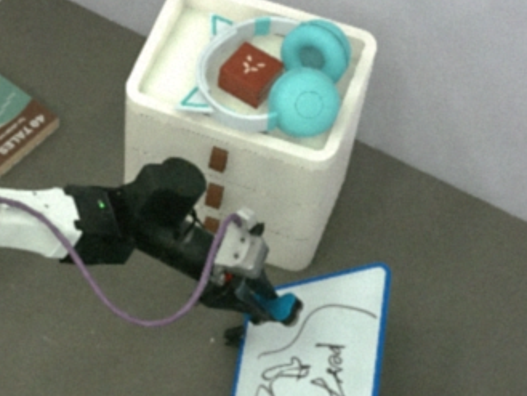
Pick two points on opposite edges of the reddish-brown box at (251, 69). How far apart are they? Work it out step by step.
Physical span: about 6.6 cm
Opposite edges: (236, 97), (263, 51)
Span in the image = sqrt((263 - 236)^2 + (97 - 51)^2) = 53 px
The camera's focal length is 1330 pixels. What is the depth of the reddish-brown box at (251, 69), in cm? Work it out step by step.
Distance from the camera = focal length * physical span / span in the image = 1330 * 6.6 / 53 = 165.6 cm
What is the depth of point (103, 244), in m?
1.441
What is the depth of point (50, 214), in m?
1.411
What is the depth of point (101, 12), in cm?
206.3
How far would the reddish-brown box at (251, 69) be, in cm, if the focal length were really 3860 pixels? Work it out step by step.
Distance from the camera = focal length * physical span / span in the image = 3860 * 6.6 / 53 = 480.7 cm
